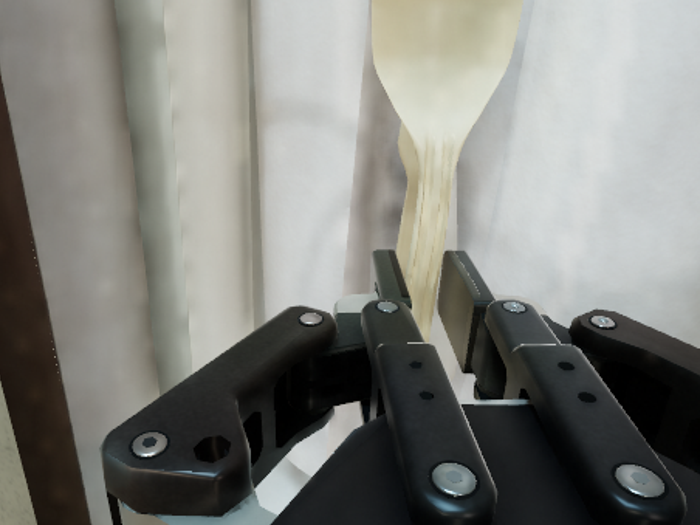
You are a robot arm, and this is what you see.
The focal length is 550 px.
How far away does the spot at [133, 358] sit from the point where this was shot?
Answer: approx. 16.9 centimeters
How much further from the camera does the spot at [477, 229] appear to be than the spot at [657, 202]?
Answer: approx. 4.2 centimeters
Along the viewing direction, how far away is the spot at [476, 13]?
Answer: approx. 14.4 centimeters
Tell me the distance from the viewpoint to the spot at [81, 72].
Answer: approx. 13.0 centimeters
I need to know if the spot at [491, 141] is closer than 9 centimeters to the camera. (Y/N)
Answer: N
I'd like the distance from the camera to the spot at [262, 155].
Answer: approx. 20.4 centimeters
